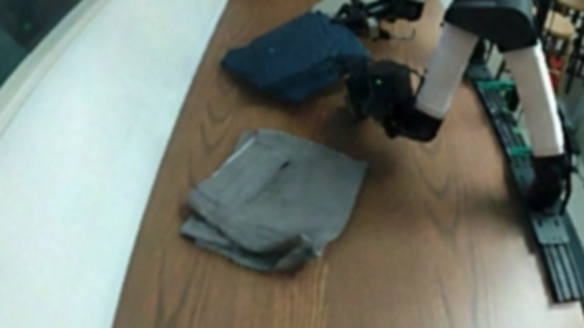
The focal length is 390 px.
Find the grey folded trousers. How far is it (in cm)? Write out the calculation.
Position in the image: (306, 209)
Opposite edges: (210, 178), (343, 228)
Apparent size = √((343 - 210)² + (228 - 178)²) = 142 px
Physical size ≈ 26.7 cm
Distance = focal length · physical size / apparent size = 390 · 26.7 / 142 = 73.3 cm
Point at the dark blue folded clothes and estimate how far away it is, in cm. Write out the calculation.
Position in the image: (288, 58)
Opposite edges: (251, 82), (352, 33)
Apparent size = √((352 - 251)² + (82 - 33)²) = 112 px
Physical size ≈ 27.1 cm
Distance = focal length · physical size / apparent size = 390 · 27.1 / 112 = 94.4 cm
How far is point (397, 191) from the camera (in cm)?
72.9
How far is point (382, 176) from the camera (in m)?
0.754
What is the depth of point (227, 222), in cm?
66.9
